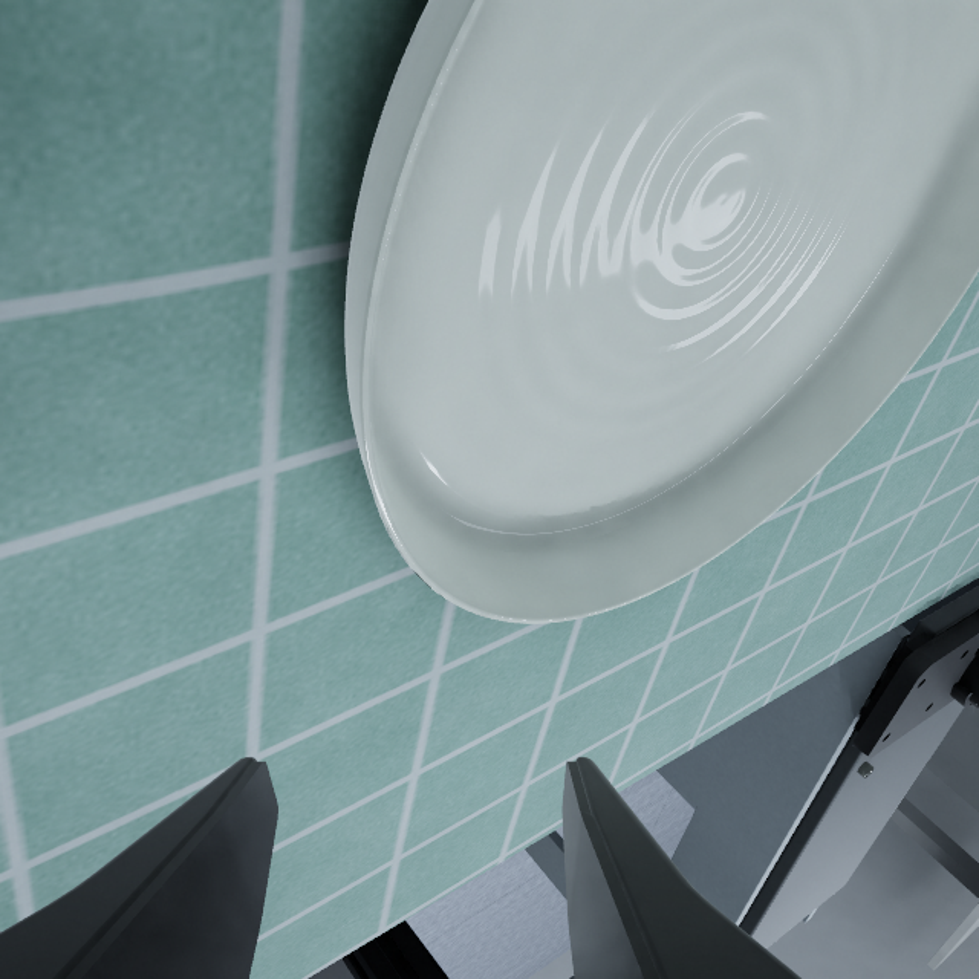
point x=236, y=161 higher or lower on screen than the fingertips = higher
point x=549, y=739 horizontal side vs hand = right
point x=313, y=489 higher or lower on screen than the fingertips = higher
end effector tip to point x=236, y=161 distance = 3 inches
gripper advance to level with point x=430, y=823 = 3 inches
